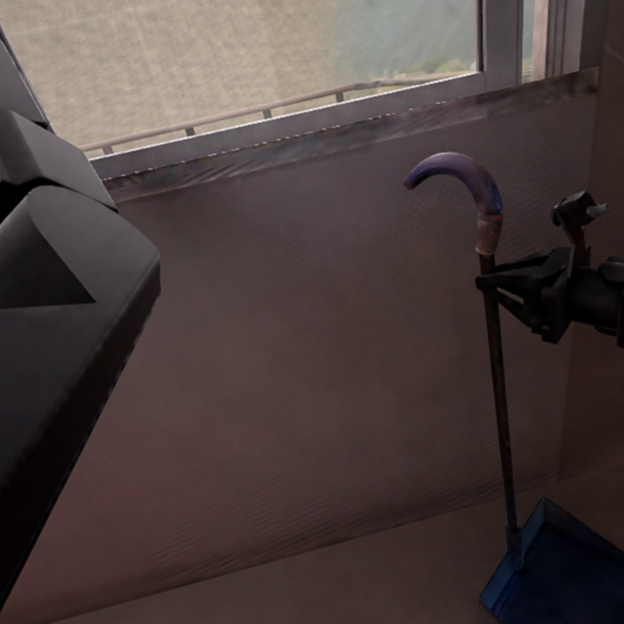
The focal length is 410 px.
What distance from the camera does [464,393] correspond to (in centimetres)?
73.4

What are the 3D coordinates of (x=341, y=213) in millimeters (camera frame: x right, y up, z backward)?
(42, 136, -544)

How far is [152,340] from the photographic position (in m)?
0.612

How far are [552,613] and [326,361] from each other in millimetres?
583

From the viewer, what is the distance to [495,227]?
1.360ft

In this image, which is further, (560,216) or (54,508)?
(54,508)

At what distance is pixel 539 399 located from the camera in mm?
765

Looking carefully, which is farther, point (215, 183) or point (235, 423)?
point (235, 423)

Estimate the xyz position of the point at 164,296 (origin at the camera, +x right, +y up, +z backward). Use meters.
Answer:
(-0.204, 0.023, -0.579)

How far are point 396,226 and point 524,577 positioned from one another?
695 millimetres

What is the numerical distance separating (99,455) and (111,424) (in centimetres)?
7.3

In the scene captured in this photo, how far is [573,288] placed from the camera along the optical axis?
37.8 centimetres

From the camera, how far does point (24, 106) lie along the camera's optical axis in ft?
1.018

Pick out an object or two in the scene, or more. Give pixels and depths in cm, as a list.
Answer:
- blue dustpan [565, 618]: 69.0 cm

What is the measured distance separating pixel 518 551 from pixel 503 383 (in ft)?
1.271

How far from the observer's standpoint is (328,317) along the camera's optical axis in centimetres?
62.4

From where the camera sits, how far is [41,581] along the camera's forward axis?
2.797 feet

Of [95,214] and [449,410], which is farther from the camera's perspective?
[449,410]
